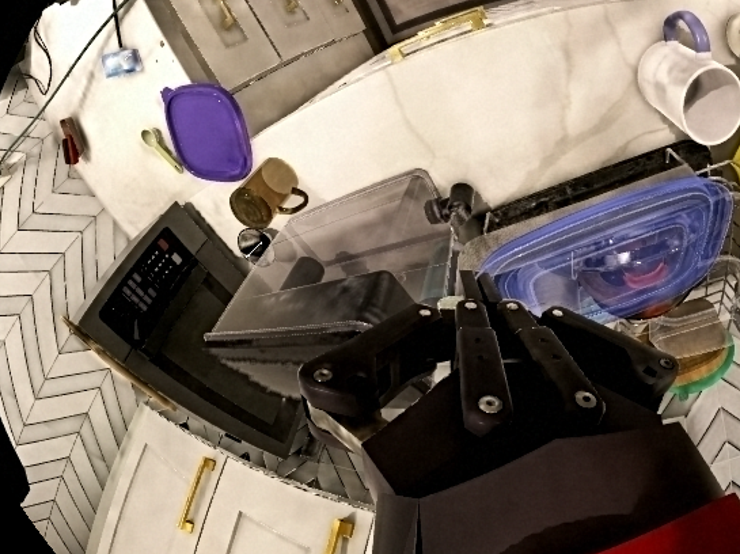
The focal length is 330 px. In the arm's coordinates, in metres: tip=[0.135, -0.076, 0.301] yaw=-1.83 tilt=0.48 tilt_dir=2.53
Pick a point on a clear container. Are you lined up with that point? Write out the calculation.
Clear container: at (325, 276)
Spot straight below the gripper: (484, 116)
Gap right in the picture ≈ -0.129 m
Gap up in the picture ≈ -0.110 m
Picture right, in the arm's axes = (cos(yaw), sin(yaw)) = (cos(-1.83), sin(-1.83)) = (-0.256, -0.967)
Picture up, in the arm's axes = (-sin(yaw), cos(yaw)) = (0.967, -0.256)
Move = gap right × picture right + gap up × picture up = -0.129 × (-0.256, -0.967) + (-0.110) × (0.967, -0.256) = (-0.073, 0.153) m
New position = tip + move = (0.135, -0.076) + (-0.073, 0.153) = (0.062, 0.077) m
Length of the move = √((-0.073)² + 0.153²) = 0.170 m
Lined up (within 0.02 m)? 0.170 ≥ 0.02, so no
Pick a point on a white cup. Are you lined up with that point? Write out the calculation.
White cup: at (706, 95)
Spot straight below the gripper: (484, 116)
Gap right in the picture ≈ 0.234 m
Gap up in the picture ≈ 0.104 m
Picture right, in the arm's axes = (cos(yaw), sin(yaw)) = (cos(-1.83), sin(-1.83)) = (-0.256, -0.967)
Picture up, in the arm's axes = (-sin(yaw), cos(yaw)) = (0.967, -0.256)
Move = gap right × picture right + gap up × picture up = 0.234 × (-0.256, -0.967) + 0.104 × (0.967, -0.256) = (0.041, -0.253) m
New position = tip + move = (0.135, -0.076) + (0.041, -0.253) = (0.176, -0.329) m
Length of the move = √(0.041² + (-0.253)²) = 0.256 m
Lined up (within 0.02 m)? 0.256 ≥ 0.02, so no
